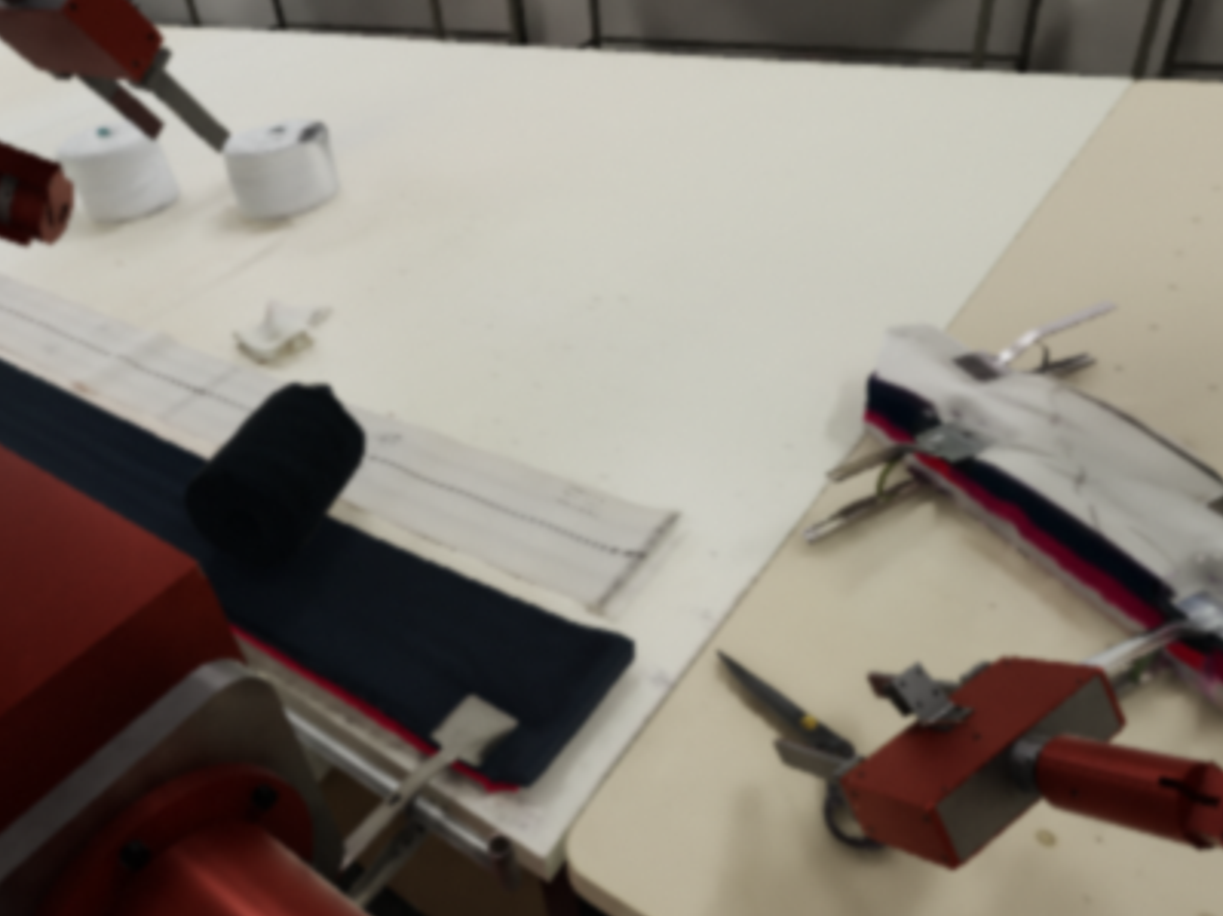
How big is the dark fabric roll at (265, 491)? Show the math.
True size ~ 20.1 cm
Edges: (216, 547), (342, 406)
Size in the image = sqrt((342 - 216)**2 + (547 - 406)**2) = 189 px
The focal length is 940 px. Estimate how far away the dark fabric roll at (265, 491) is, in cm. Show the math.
Depth = focal length * true size / size in the image = 940 * 20.1 / 189 = 100.0 cm
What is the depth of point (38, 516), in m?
0.387
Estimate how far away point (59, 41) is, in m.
0.738
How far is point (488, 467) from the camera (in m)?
1.105
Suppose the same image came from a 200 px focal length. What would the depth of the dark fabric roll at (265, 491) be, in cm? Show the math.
Depth = focal length * true size / size in the image = 200 * 20.1 / 189 = 21.3 cm
